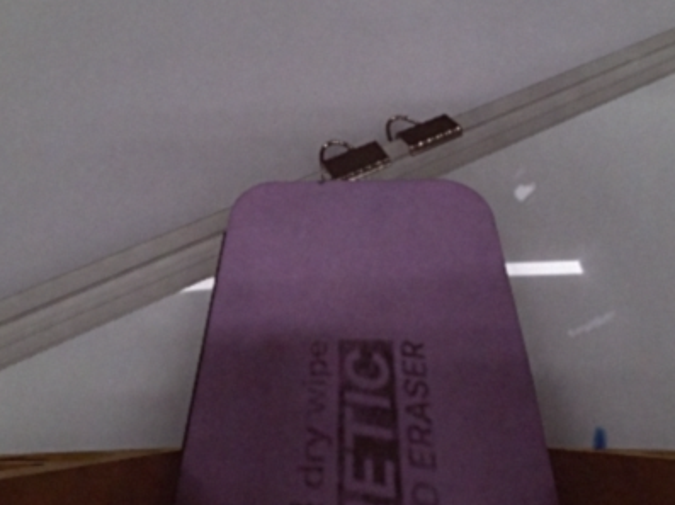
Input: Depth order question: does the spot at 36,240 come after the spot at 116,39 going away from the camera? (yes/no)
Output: no
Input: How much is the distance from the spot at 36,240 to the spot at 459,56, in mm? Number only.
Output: 163
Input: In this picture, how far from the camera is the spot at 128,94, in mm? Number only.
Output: 142
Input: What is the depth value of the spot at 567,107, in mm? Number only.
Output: 117
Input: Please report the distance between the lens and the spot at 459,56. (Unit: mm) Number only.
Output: 147
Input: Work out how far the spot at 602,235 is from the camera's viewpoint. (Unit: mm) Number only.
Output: 97
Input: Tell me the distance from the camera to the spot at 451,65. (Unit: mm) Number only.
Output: 145
